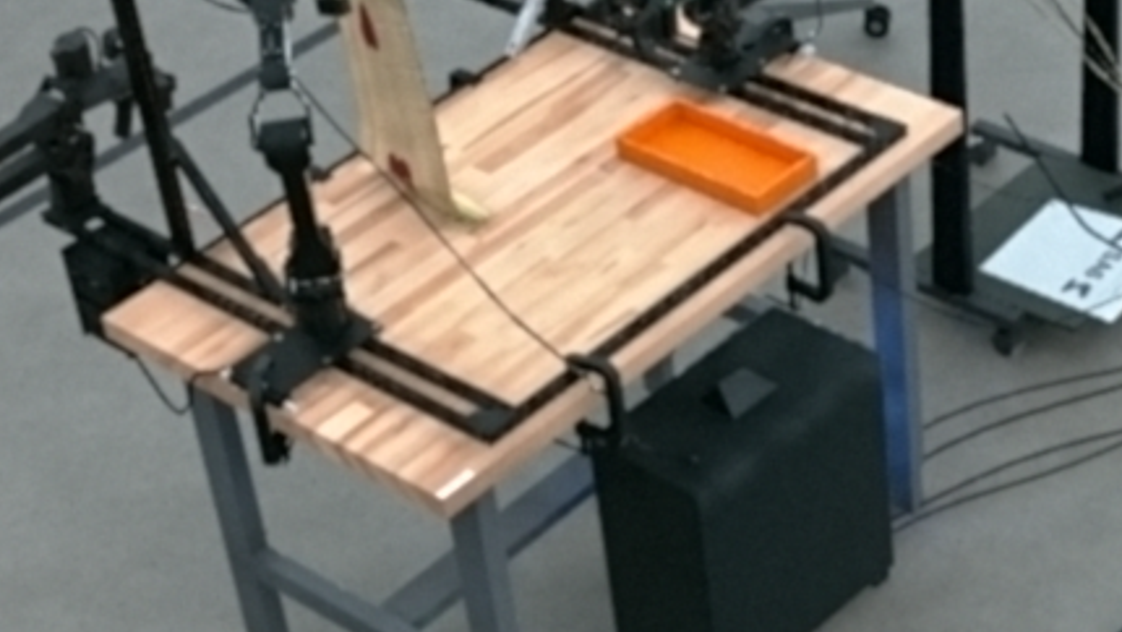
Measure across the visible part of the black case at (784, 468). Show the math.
Physical size ≈ 61.0 cm
Endpoints: (613, 614), (884, 384)
Size in the image = √((884 − 613)² + (614 − 384)²) = 355 px
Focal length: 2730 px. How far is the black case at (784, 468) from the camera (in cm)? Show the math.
Distance = focal length × physical size ÷ size in the image = 2730 × 61.0 ÷ 355 = 469.1 cm
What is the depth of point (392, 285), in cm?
429.1
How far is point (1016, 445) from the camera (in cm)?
518.0
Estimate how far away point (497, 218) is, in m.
4.426
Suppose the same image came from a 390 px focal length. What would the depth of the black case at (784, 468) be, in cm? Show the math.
Distance = focal length × physical size ÷ size in the image = 390 × 61.0 ÷ 355 = 67.0 cm
